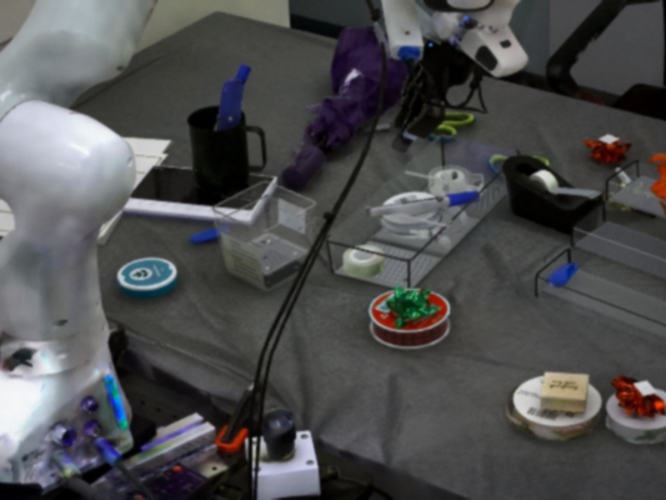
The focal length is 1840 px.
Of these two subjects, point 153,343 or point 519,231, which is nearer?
point 153,343

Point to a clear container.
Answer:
(278, 210)

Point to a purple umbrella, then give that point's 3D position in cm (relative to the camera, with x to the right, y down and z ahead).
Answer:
(349, 55), at (2.5, -29.7, 281.7)

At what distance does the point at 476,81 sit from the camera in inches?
96.59

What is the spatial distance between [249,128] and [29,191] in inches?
31.02

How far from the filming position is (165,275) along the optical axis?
2396mm

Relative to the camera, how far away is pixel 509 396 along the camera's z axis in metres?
2.133

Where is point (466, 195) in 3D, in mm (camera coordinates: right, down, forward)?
(180, -73, 2479)

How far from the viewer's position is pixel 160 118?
112.04 inches

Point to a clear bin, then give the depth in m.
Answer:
[274, 271], 2.365 m

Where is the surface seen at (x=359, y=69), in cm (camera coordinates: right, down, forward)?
(4.0, -27.4, 279.8)

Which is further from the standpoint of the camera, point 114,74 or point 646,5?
point 646,5

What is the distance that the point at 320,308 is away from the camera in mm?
2343

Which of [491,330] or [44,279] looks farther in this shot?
[491,330]

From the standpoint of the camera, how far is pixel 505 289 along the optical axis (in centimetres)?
235.7

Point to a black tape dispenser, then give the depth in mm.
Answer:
(530,205), 2489 mm

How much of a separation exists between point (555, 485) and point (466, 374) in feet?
0.775

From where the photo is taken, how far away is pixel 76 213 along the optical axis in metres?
1.785

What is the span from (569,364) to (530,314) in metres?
0.119

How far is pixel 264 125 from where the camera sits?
280.4 centimetres

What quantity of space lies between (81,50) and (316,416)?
54.9 centimetres
